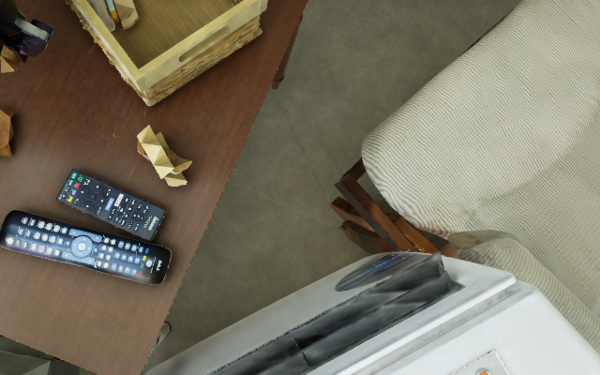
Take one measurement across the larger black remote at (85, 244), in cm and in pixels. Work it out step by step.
Physical span ≈ 4.7 cm
Opposite edges: (80, 266), (89, 228)
Apparent span = sqrt((89 - 80)^2 + (266 - 228)^2) = 39 px
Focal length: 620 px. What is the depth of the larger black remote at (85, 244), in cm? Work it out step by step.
Depth = focal length * physical span / apparent span = 620 * 4.7 / 39 = 74.7 cm
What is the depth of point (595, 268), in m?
1.010
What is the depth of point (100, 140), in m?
0.815
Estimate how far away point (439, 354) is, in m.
0.579
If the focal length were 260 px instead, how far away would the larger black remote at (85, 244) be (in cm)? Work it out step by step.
Depth = focal length * physical span / apparent span = 260 * 4.7 / 39 = 31.3 cm
